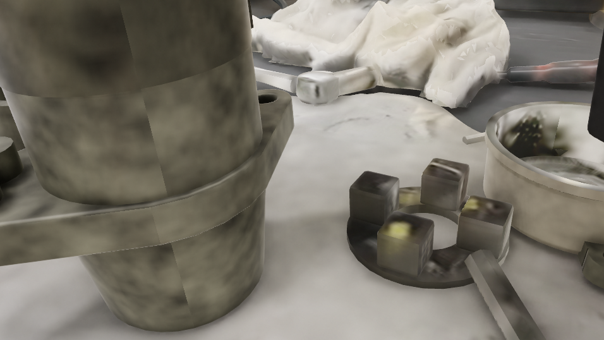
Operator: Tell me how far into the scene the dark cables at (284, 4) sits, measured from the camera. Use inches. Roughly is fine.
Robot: 19
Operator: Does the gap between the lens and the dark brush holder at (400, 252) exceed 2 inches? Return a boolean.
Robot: true
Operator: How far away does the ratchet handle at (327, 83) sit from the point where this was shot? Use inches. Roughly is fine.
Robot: 11
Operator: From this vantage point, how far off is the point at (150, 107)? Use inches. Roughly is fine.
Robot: 4
